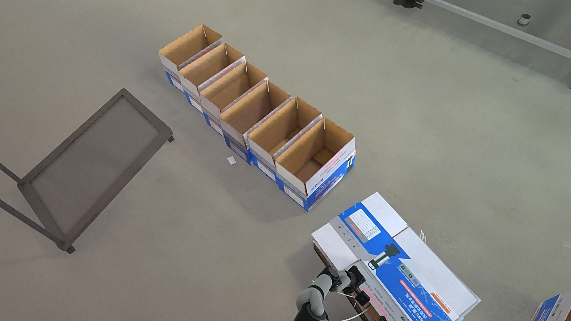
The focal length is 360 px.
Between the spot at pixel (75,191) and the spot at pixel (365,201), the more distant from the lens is the spot at pixel (75,191).
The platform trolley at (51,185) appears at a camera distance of 2.09 m.
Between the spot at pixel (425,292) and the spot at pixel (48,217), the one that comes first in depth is the spot at pixel (425,292).
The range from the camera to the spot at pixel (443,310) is 1.44 m.
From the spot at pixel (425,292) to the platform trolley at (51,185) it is 2.08 m.
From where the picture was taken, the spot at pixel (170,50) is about 2.49 m away.
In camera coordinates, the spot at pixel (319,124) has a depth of 1.99 m.
